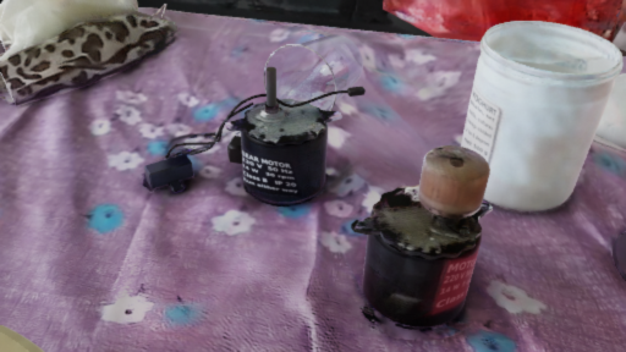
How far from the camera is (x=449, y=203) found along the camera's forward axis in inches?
11.31

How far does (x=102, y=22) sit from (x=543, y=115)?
1.420 ft

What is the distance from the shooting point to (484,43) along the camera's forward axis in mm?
375

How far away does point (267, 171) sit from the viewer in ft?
1.28

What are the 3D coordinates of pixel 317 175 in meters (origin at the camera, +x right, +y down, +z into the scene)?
(0.003, 0.000, 0.403)

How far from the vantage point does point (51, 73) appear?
0.52 metres

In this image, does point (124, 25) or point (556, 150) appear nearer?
point (556, 150)

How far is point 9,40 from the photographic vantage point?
0.57 meters

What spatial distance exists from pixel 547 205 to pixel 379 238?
0.16m

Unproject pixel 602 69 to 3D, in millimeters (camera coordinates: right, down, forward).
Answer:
(195, -72, 388)

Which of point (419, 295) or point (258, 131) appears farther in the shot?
point (258, 131)

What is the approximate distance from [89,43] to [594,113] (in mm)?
444

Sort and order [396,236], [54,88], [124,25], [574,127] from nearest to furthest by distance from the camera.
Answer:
[396,236]
[574,127]
[54,88]
[124,25]

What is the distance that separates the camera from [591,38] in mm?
392

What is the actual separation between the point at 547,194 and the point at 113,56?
40.6 centimetres

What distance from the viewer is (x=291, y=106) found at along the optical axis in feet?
1.30

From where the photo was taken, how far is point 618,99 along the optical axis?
480 mm
